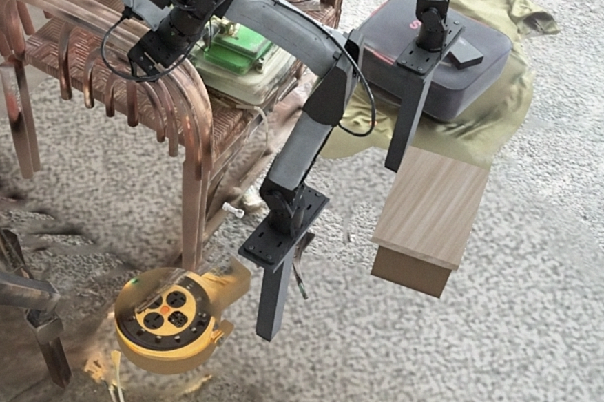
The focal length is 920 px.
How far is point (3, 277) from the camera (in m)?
1.684
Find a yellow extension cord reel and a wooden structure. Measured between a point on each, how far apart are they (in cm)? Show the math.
Yellow extension cord reel: pixel (174, 311), depth ≈ 203.8 cm
Wooden structure: pixel (421, 207), depth ≈ 209.5 cm
Gap across the image ≈ 60.8 cm
Depth gap = 209.5 - 203.8 = 5.7 cm
Straight-line distance = sqrt(gap across the image^2 + depth gap^2) = sqrt(60.8^2 + 5.7^2) = 61.1 cm
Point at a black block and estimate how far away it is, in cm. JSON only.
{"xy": [465, 58], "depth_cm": 238.4}
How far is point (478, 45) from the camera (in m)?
2.453
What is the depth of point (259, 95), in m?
1.956
